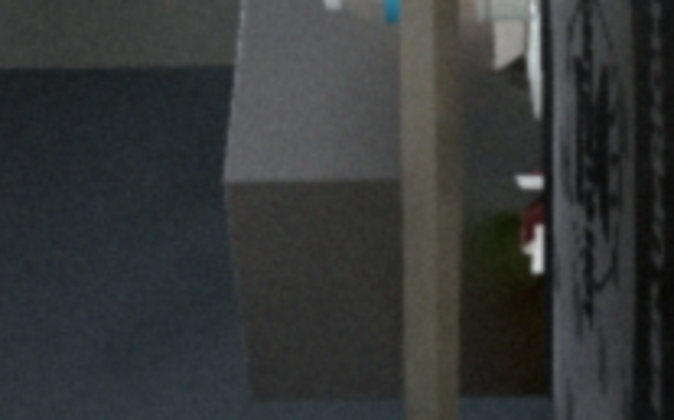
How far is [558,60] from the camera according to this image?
1.252 ft

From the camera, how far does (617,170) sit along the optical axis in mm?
313

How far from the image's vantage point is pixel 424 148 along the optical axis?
0.089m

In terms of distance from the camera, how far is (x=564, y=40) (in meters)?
0.371

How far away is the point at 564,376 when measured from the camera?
39.1 centimetres

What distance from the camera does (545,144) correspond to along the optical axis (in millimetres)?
408
